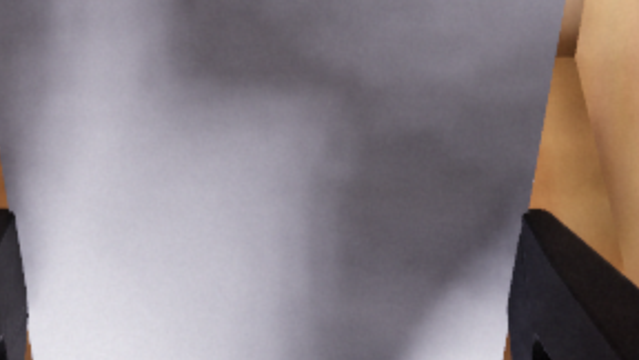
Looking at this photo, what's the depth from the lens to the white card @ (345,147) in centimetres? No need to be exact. 15 centimetres.
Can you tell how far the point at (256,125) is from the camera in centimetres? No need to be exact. 15 centimetres.
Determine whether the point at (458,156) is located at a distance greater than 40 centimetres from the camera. No.
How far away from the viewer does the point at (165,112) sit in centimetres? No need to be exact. 15 centimetres.
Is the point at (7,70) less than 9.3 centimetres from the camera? No.
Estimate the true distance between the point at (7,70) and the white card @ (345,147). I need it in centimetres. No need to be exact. 3 centimetres.
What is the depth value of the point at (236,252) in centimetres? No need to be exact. 16 centimetres.
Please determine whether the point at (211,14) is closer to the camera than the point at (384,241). Yes.
